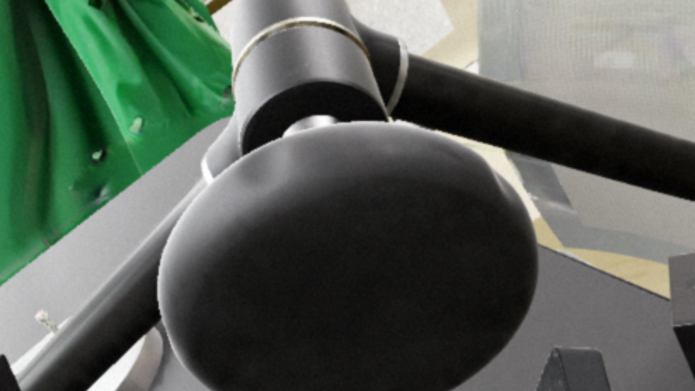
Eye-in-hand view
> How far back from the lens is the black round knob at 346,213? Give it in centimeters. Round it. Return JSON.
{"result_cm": 12}
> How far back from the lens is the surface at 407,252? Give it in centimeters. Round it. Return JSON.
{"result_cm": 13}
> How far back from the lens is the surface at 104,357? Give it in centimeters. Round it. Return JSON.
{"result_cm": 22}
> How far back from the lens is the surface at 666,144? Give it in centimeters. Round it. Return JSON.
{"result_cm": 25}
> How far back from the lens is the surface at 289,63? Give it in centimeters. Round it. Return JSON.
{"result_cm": 18}
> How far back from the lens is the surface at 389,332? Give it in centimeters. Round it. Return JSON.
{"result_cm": 14}
